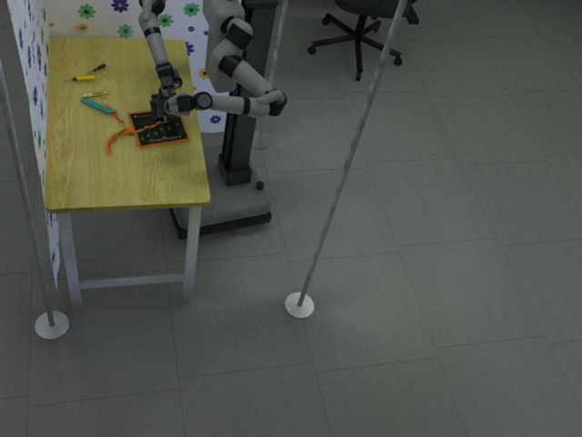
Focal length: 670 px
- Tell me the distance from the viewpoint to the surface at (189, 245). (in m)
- 2.75 m
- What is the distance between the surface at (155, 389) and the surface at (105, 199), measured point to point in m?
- 0.87 m
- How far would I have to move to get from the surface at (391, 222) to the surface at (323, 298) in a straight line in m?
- 0.65 m
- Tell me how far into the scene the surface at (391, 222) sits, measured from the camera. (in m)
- 3.59 m
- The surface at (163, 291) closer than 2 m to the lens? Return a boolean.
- false
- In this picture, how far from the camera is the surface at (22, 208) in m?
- 3.24 m
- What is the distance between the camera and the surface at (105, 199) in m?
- 2.43 m
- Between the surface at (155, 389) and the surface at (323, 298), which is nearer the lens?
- the surface at (155, 389)
